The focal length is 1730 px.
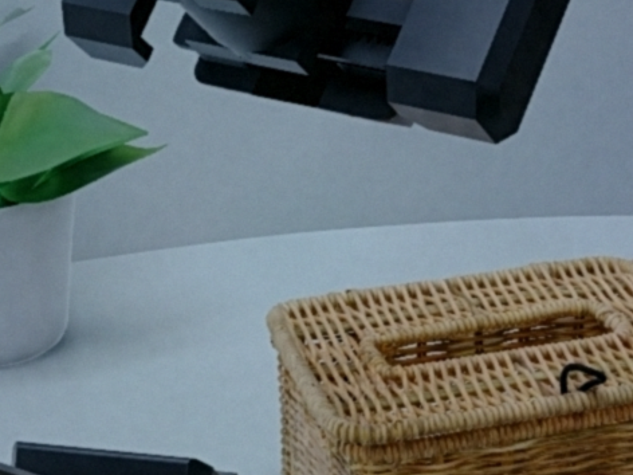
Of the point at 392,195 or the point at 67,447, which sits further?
the point at 392,195

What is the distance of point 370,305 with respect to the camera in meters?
0.788

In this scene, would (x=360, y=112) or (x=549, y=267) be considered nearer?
(x=360, y=112)

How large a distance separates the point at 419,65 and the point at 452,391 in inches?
7.87

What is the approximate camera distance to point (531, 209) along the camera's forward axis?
4.117 feet

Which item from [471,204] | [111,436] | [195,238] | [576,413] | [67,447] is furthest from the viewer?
[471,204]

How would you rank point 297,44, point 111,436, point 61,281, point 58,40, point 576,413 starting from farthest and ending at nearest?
point 58,40 → point 61,281 → point 111,436 → point 576,413 → point 297,44

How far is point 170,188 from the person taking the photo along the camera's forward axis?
43.89 inches

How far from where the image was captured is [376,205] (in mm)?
1192

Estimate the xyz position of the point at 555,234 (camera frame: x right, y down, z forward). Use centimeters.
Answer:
(15.1, -0.2, 109.6)

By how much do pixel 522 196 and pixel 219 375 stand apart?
1.258ft

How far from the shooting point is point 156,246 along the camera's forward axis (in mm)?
1125

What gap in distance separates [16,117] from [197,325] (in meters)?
0.176

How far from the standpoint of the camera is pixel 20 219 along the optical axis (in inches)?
35.81

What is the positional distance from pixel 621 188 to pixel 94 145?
1.780 ft

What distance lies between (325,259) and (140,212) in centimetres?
12.9

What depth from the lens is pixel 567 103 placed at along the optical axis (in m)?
1.236

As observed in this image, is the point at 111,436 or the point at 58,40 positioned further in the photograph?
the point at 58,40

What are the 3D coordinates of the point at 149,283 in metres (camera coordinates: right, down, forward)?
(-0.101, 0.028, 1.047)

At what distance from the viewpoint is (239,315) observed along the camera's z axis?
100.3 cm

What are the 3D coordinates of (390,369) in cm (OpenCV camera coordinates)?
(3.1, 5.5, 72.6)

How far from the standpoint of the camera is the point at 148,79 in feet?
3.544

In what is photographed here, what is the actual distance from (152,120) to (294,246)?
0.120 meters
